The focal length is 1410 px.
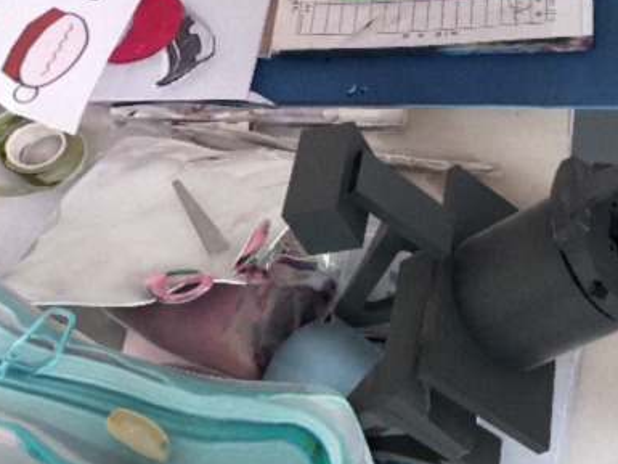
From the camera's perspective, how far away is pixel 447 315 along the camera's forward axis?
0.534 metres

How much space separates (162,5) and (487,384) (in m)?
0.361

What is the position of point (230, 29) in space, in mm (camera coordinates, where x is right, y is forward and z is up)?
(-44, 787, 113)

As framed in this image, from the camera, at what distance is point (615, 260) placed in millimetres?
503

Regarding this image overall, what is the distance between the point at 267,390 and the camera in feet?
1.768

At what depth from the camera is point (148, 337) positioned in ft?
2.129

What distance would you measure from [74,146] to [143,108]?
43 mm

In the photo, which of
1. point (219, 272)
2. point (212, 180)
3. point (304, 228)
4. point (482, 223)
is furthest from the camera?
point (212, 180)

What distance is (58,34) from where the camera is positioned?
723mm

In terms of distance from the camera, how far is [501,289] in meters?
0.523

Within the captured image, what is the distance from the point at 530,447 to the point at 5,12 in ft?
1.193

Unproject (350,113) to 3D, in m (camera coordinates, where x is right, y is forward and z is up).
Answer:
(0.022, 0.732, 0.062)

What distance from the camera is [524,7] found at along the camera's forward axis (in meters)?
0.753

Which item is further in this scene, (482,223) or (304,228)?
(482,223)

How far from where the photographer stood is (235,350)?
0.626 metres

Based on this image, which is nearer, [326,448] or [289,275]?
[326,448]

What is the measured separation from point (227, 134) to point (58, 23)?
0.104 meters
